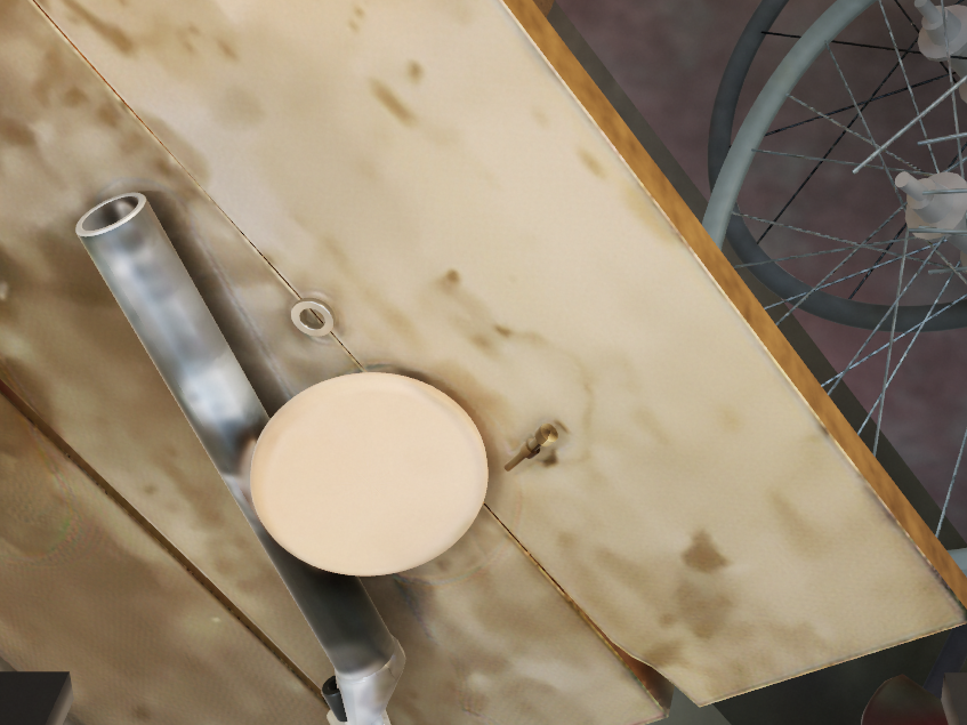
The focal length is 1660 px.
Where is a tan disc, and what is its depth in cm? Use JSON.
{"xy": [376, 506], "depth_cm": 63.2}
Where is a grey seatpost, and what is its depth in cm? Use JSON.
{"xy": [129, 228], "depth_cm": 57.6}
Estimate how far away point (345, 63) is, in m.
0.54
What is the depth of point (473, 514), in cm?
64.1
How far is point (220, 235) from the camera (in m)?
0.60
